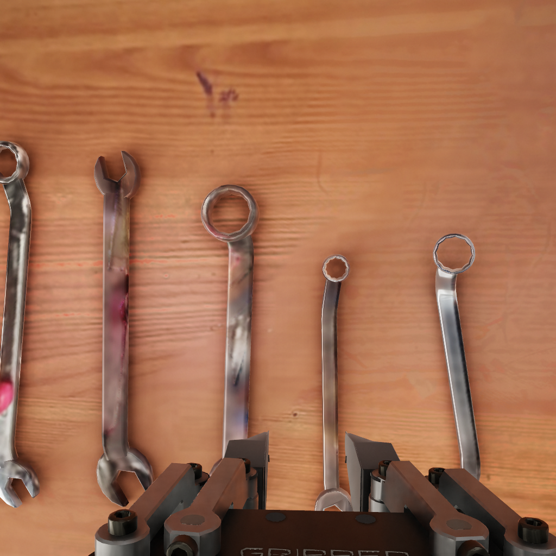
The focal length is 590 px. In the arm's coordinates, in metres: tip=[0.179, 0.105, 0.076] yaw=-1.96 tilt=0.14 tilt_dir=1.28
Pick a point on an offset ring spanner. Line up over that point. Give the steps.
Offset ring spanner: at (448, 315)
Where the gripper would land: (321, 387)
Error right in the image ~ 0.060 m
Error up in the image ~ 0.040 m
Image right, in the arm's axes = (cos(yaw), sin(yaw)) = (cos(-1.96), sin(-1.96)) = (-0.379, -0.925)
Image up, in the arm's axes = (-sin(yaw), cos(yaw)) = (0.925, -0.379)
Move = error right * image right + error up * image up = 0.060 * (-0.379, -0.925) + 0.040 * (0.925, -0.379) = (0.014, -0.071) m
Goal = tip + move = (0.179, 0.105) + (0.014, -0.071) = (0.193, 0.034) m
Length of the move = sqrt(0.014**2 + (-0.071)**2) = 0.072 m
Lined up to begin with (within 0.02 m)? 0.072 >= 0.02, so no
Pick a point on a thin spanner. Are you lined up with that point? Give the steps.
Thin spanner: at (328, 318)
Where the gripper would land: (321, 387)
Error right in the image ~ 0.002 m
Error up in the image ~ 0.037 m
Image right, in the arm's axes = (cos(yaw), sin(yaw)) = (cos(-1.96), sin(-1.96)) = (-0.379, -0.925)
Image up, in the arm's axes = (-sin(yaw), cos(yaw)) = (0.925, -0.379)
Move = error right * image right + error up * image up = 0.002 * (-0.379, -0.925) + 0.037 * (0.925, -0.379) = (0.033, -0.016) m
Goal = tip + move = (0.179, 0.105) + (0.033, -0.016) = (0.212, 0.089) m
Length of the move = sqrt(0.033**2 + (-0.016)**2) = 0.037 m
Lined up (within 0.02 m)? 0.037 >= 0.02, so no
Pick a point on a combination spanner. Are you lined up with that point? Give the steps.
Combination spanner: at (240, 288)
Where the gripper would land: (321, 387)
Error right in the image ~ -0.042 m
Error up in the image ~ 0.051 m
Image right, in the arm's axes = (cos(yaw), sin(yaw)) = (cos(-1.96), sin(-1.96)) = (-0.379, -0.925)
Image up, in the arm's axes = (-sin(yaw), cos(yaw)) = (0.925, -0.379)
Move = error right * image right + error up * image up = -0.042 * (-0.379, -0.925) + 0.051 * (0.925, -0.379) = (0.063, 0.020) m
Goal = tip + move = (0.179, 0.105) + (0.063, 0.020) = (0.242, 0.125) m
Length of the move = sqrt(0.063**2 + 0.020**2) = 0.066 m
Lined up (within 0.02 m)? 0.066 >= 0.02, so no
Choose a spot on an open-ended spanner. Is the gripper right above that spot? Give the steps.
Open-ended spanner: at (115, 237)
Where the gripper would land: (321, 387)
Error right in the image ~ -0.109 m
Error up in the image ~ 0.075 m
Image right, in the arm's axes = (cos(yaw), sin(yaw)) = (cos(-1.96), sin(-1.96)) = (-0.379, -0.925)
Image up, in the arm's axes = (-sin(yaw), cos(yaw)) = (0.925, -0.379)
Move = error right * image right + error up * image up = -0.109 * (-0.379, -0.925) + 0.075 * (0.925, -0.379) = (0.111, 0.072) m
Goal = tip + move = (0.179, 0.105) + (0.111, 0.072) = (0.290, 0.177) m
Length of the move = sqrt(0.111**2 + 0.072**2) = 0.132 m
Lined up (within 0.02 m)? 0.132 >= 0.02, so no
